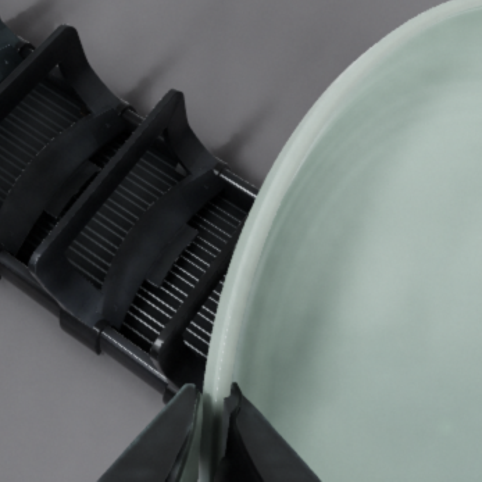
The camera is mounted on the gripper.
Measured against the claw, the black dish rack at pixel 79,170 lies left.
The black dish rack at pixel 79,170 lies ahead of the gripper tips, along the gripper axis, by 0.248 metres.
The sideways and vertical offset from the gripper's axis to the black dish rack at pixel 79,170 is 0.068 metres left and 0.015 metres down.
